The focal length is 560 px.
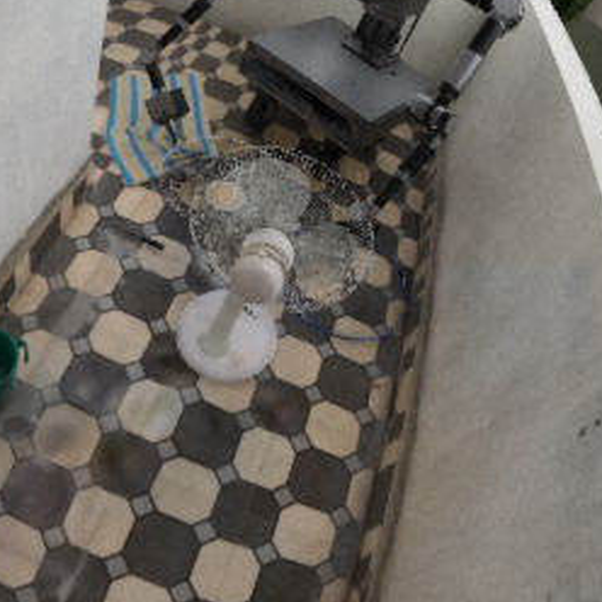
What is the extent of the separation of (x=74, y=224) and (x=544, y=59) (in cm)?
145.9

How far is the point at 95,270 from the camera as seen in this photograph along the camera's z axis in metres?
1.43

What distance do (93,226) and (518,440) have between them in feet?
4.04

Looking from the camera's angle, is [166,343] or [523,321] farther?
[166,343]

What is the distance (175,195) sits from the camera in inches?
66.47

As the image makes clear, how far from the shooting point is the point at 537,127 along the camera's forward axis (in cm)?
134.4

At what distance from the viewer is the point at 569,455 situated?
2.471 ft

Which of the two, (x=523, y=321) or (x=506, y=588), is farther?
(x=523, y=321)

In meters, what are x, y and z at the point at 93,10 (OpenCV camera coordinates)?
(-0.441, -0.644, 1.053)

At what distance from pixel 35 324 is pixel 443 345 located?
3.405ft

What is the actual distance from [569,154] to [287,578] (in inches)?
44.73

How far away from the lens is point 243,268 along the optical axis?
1098mm

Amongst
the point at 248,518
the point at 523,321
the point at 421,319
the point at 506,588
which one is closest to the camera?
the point at 506,588

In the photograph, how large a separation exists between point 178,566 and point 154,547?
0.222ft

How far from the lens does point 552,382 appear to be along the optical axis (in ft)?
2.89

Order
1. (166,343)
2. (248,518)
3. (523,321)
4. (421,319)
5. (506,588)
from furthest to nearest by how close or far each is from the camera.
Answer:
(421,319) → (166,343) → (248,518) → (523,321) → (506,588)

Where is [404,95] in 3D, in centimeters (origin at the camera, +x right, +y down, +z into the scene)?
(36.2, -69.7, 180.2)

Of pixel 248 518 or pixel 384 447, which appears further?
pixel 384 447

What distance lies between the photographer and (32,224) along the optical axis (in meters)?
1.27

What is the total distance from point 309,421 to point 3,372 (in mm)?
769

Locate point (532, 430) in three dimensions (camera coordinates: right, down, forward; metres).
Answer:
(0.396, 0.215, 0.874)

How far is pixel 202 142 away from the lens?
1.86m

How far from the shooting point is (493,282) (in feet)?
4.17
